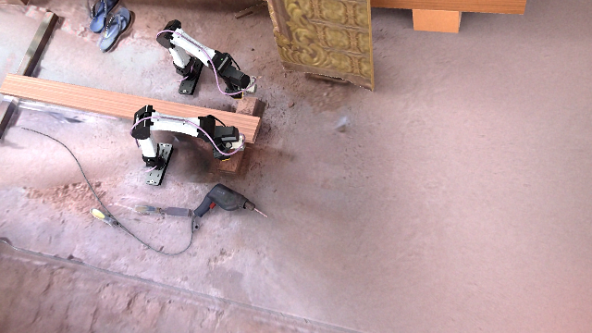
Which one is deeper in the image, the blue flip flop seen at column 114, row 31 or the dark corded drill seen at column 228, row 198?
blue flip flop
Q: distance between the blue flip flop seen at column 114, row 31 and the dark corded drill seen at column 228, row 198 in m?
1.21
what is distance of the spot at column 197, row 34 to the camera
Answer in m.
2.71
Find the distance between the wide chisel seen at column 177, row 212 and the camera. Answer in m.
2.34
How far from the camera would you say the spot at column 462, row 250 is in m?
2.00
